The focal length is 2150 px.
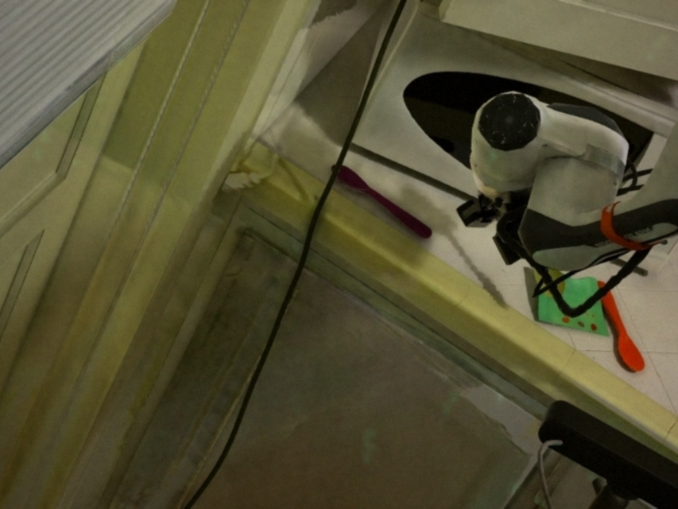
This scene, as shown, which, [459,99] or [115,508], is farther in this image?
[115,508]

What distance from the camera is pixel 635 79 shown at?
9.036ft

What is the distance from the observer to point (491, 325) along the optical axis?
2.714 meters

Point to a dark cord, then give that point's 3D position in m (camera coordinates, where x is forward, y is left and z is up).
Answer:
[382, 49], at (2.621, -0.053, 0.250)

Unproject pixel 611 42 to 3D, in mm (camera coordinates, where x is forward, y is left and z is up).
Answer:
(2577, -327, 254)

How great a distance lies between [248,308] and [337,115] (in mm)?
285

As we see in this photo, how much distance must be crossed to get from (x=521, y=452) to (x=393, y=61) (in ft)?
1.758

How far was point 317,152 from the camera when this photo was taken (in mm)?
2828

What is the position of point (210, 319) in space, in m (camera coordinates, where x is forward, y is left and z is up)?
(2.926, 0.175, -0.088)

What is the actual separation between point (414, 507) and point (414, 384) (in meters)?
0.207

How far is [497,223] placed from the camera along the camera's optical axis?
2.520m

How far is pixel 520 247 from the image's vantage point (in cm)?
249.9

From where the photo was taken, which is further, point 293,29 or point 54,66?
point 293,29

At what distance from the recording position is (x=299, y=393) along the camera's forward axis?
292.4 cm

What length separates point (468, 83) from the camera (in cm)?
273.3

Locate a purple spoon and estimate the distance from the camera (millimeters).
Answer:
[353,177], 2810 millimeters

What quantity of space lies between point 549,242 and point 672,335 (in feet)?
1.643

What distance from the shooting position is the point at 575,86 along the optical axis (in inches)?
106.47

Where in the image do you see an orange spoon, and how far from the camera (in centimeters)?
[628,351], 277.5 centimeters

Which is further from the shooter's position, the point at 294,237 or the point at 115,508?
the point at 115,508
